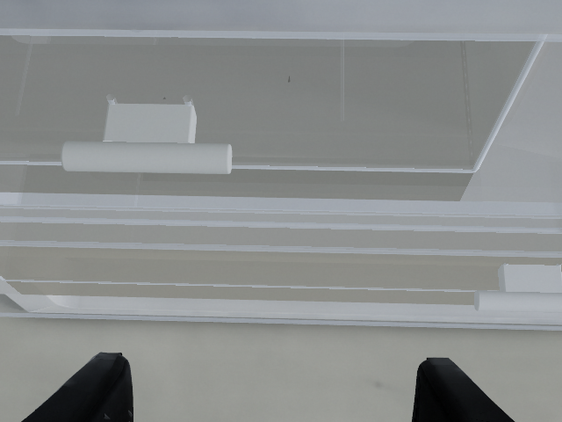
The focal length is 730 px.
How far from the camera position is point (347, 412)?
286 mm

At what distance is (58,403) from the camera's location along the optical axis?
9.9 cm

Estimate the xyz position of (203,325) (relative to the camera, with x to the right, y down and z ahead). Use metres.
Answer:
(-0.032, 0.047, 0.300)

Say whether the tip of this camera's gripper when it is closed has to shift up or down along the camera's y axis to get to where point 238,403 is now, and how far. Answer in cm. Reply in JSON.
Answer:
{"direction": "down", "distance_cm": 4.4}

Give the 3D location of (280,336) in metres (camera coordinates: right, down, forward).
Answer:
(0.000, 0.051, 0.298)

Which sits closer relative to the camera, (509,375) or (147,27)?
(147,27)

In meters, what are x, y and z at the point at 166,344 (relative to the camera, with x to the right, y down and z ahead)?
(-0.047, 0.054, 0.298)

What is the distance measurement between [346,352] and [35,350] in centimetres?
12.6

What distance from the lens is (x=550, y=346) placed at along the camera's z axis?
11.56 inches

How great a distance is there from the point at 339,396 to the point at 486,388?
0.06 metres

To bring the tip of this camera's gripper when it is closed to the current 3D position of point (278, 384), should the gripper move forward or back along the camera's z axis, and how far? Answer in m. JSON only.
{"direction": "forward", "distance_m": 0.168}

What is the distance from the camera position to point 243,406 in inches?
11.31

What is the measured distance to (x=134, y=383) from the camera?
0.29 metres

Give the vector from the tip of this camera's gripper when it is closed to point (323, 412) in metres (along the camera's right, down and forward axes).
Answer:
(0.018, 0.047, 0.163)

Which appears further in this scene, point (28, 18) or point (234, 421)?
point (234, 421)

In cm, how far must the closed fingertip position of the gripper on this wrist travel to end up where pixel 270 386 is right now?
17.2

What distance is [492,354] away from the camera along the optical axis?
0.961 feet

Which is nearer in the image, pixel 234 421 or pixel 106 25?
pixel 106 25

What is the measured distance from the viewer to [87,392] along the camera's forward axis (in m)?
0.10

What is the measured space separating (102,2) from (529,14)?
5.1 cm

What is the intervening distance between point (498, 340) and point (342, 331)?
6.2cm

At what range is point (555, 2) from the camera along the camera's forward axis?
0.282 feet

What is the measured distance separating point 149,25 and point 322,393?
221 mm

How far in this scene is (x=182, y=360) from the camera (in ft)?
0.97
